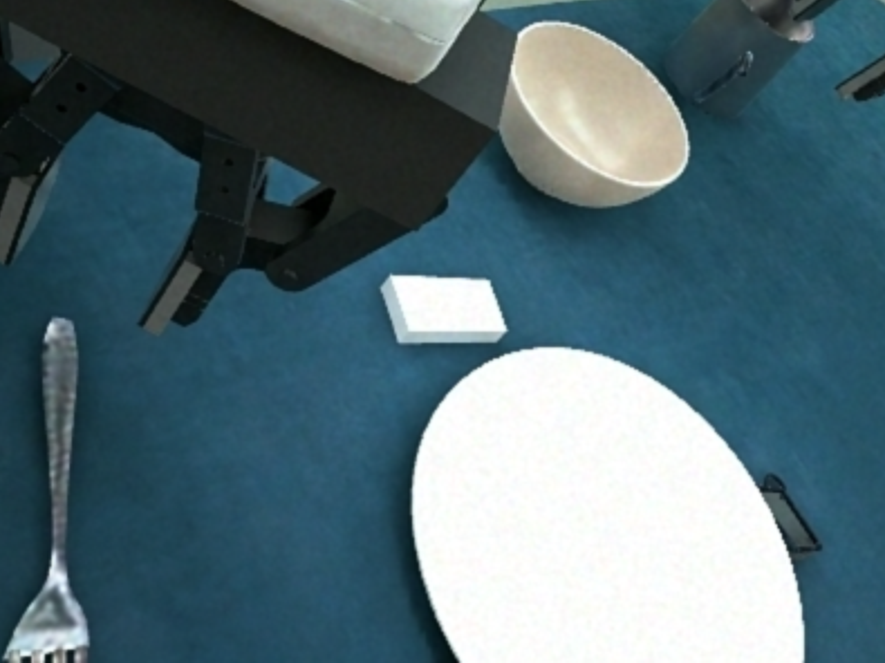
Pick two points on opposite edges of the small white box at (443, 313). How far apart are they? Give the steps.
True size ≈ 3.3 cm
Edge pixels: (443, 277), (443, 342)
Size in the image = 342 - 277 = 65 px
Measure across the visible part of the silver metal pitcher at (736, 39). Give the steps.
True size ≈ 6.7 cm
Edge pixels: (703, 9), (775, 76)
Size in the image = √((775 - 703)² + (76 - 9)²) = 98 px
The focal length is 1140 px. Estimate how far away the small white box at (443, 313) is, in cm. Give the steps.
Depth = focal length × true size / size in the image = 1140 × 3.3 / 65 = 57.9 cm
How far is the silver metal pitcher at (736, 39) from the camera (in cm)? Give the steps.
Depth = focal length × true size / size in the image = 1140 × 6.7 / 98 = 77.9 cm
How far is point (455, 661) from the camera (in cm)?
45.8
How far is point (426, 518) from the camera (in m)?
0.470
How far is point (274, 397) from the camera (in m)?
0.488
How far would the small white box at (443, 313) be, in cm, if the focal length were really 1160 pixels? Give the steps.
Depth = focal length × true size / size in the image = 1160 × 3.3 / 65 = 58.9 cm
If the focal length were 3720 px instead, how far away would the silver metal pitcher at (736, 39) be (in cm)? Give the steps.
Depth = focal length × true size / size in the image = 3720 × 6.7 / 98 = 254.3 cm
